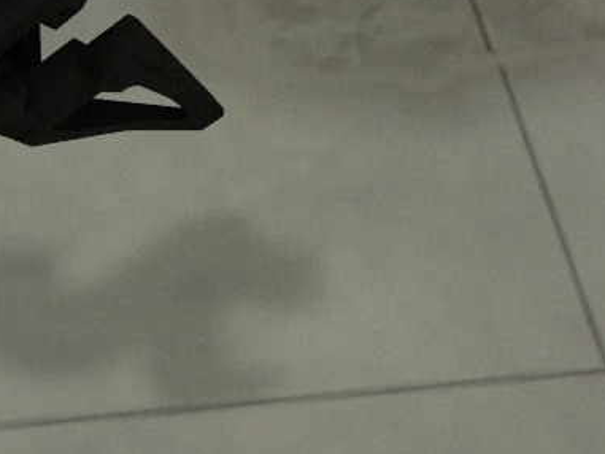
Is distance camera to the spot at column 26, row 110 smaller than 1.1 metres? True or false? True
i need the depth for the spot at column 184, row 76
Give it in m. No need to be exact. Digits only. 0.50
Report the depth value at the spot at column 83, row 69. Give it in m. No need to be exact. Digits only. 0.47
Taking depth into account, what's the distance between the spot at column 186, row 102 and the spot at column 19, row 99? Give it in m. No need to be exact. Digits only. 0.06
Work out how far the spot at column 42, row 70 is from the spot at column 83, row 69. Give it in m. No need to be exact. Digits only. 0.02
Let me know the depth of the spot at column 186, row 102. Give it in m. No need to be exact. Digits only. 0.51
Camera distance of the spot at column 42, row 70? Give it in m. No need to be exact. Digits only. 0.48
